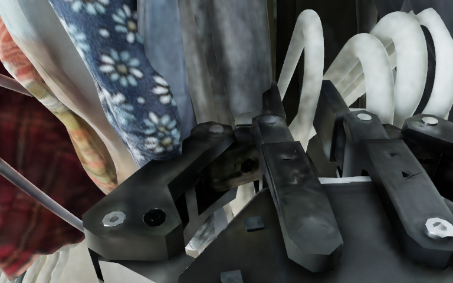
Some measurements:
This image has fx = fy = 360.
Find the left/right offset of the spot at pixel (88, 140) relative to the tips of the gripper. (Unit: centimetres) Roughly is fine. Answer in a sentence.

In the left-right direction, the spot at pixel (88, 140) is displaced from the claw by 11 cm to the left.

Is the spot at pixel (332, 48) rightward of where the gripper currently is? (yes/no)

Yes

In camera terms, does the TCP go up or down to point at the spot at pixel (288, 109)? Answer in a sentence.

For pointing at the spot at pixel (288, 109), the required shift in the wrist image is down.

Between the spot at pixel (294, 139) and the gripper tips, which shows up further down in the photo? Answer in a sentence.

In the photo, the spot at pixel (294, 139) appears further down.

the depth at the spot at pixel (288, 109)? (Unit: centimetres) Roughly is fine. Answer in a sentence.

The distance between the lens and the spot at pixel (288, 109) is 57 cm.

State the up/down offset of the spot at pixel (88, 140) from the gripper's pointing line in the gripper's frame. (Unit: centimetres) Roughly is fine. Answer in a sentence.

The up/down move of the end effector in its own frame that lines it up with the spot at pixel (88, 140) is 3 cm down.

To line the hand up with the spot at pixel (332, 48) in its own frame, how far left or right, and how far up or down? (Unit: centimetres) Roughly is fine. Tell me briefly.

Shift 6 cm to the right and 2 cm down.

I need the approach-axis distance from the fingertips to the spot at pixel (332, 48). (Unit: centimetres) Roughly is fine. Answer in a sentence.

Projected onto the approach axis, the distance from the fingertips to the spot at pixel (332, 48) comes to 16 cm.

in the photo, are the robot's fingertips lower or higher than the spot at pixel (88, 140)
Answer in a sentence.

The robot's fingertips are higher in the photo.

